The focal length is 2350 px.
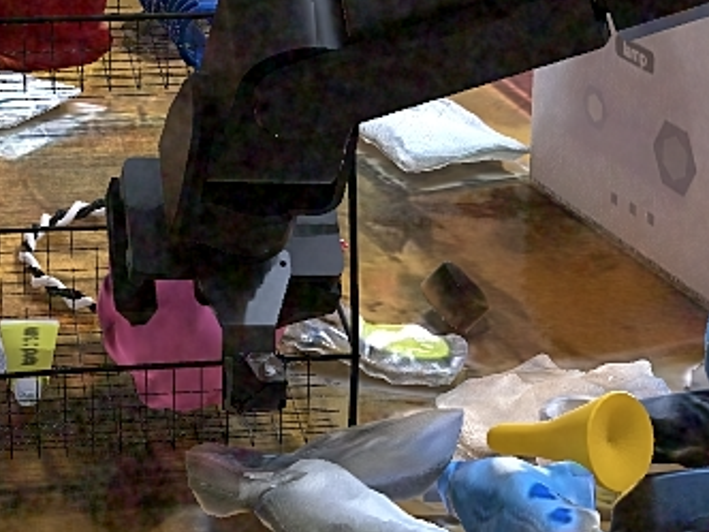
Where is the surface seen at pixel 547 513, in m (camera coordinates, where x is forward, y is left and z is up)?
(1.038, -0.085, -0.109)

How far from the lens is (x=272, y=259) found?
3.626ft

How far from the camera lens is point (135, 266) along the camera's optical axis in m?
1.089

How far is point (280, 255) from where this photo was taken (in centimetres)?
110.8

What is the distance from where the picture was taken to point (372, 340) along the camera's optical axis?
126.3 centimetres

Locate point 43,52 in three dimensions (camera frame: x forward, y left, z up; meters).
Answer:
(1.093, 0.145, 0.099)

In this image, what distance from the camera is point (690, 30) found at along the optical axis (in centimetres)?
132.5

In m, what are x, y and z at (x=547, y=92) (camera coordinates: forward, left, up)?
(1.489, -0.122, 0.109)

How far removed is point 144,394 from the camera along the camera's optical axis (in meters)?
1.130

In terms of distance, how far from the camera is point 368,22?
3.149 feet

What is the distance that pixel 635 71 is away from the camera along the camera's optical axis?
4.548 ft

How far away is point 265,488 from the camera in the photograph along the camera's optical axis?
107.9cm
